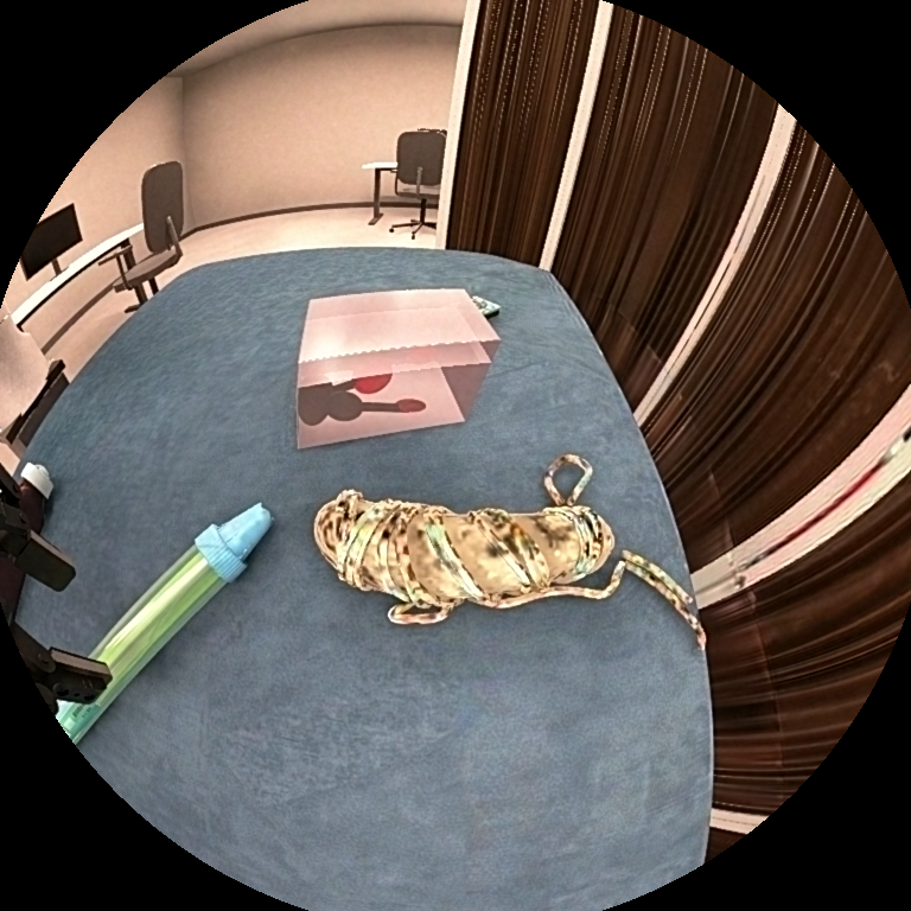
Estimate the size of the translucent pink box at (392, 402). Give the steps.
Real size ≈ 12.6 cm
Opposite edges: (296, 418), (479, 389)
Apparent size = sqrt((479 - 296)^2 + (418 - 389)^2) = 185 px
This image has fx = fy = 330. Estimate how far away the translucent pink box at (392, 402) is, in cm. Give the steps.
Distance = focal length * real size / apparent size = 330 * 12.6 / 185 = 22.5 cm
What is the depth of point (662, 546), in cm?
20.0
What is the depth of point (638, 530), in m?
0.21
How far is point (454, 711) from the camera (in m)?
0.13
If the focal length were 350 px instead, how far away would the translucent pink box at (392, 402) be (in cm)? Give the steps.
Distance = focal length * real size / apparent size = 350 * 12.6 / 185 = 23.8 cm
